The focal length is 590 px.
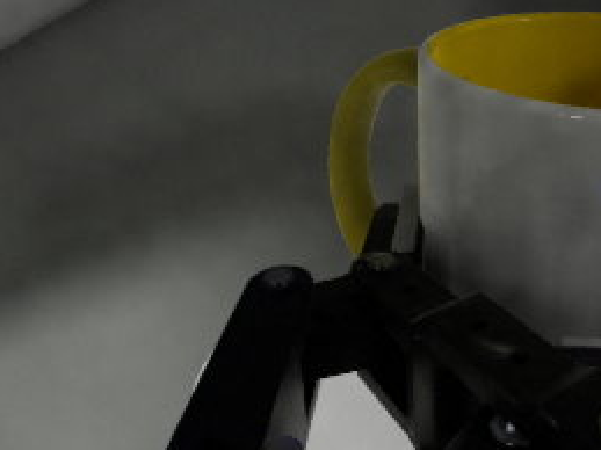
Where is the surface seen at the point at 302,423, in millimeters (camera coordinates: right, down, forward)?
(2, 33, 108)

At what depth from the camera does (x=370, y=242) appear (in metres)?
0.133

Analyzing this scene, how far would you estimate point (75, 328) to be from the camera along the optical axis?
1.138ft

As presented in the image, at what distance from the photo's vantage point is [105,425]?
0.380 m

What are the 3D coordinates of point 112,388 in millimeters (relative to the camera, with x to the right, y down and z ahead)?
(-92, 85, 363)

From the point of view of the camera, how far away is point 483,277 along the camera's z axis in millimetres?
108

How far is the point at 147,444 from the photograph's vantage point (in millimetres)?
380

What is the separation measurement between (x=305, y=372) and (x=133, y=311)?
0.753ft

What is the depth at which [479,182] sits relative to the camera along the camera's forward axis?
0.099 metres

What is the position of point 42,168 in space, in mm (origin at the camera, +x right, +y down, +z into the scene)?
(-109, -29, 300)

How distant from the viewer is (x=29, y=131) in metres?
0.292

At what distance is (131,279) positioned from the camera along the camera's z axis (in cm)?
32.0

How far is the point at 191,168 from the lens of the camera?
278 mm
